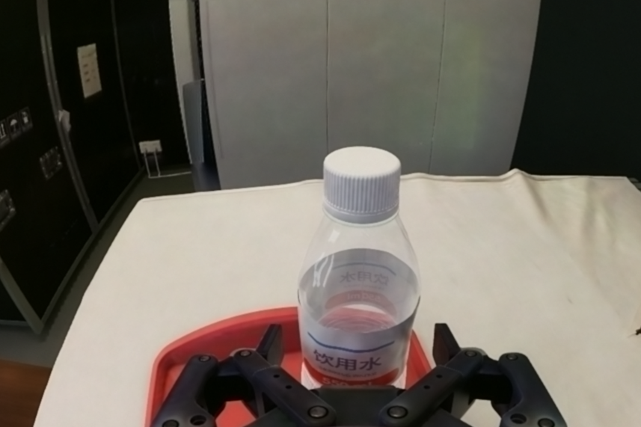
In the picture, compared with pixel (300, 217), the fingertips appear lower.
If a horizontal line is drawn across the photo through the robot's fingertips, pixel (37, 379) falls below it.
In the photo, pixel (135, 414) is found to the left of the gripper.
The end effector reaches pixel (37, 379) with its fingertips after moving 391 millimetres left, 129 millimetres down and 36 millimetres forward.
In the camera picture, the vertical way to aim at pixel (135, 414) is down.
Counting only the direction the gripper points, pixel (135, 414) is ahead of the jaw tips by 19 millimetres.
